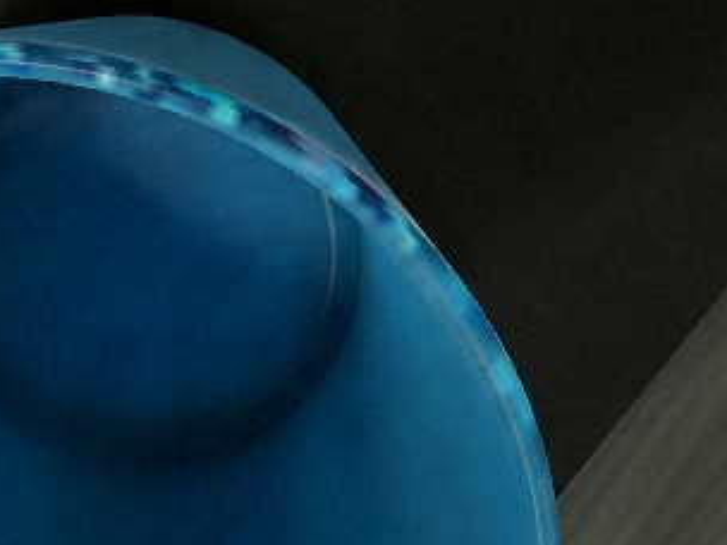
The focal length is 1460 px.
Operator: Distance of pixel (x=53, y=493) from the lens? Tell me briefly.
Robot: About 17.3 centimeters from the camera.
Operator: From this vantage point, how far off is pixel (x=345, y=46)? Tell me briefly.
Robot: 17.3 centimeters from the camera.
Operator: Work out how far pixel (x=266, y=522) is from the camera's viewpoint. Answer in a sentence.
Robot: I'd say 16.4 centimeters.
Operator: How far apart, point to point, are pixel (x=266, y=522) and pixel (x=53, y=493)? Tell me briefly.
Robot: 2.7 centimeters or so.
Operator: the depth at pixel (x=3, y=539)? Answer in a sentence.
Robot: Its depth is about 16.3 centimeters.
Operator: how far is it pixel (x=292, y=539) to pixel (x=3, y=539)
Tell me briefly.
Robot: About 3.3 centimeters apart.
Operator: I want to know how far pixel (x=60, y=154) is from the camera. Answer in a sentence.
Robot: The depth is 17.1 centimeters.
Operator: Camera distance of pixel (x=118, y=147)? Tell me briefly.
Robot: Close to 17.1 centimeters.
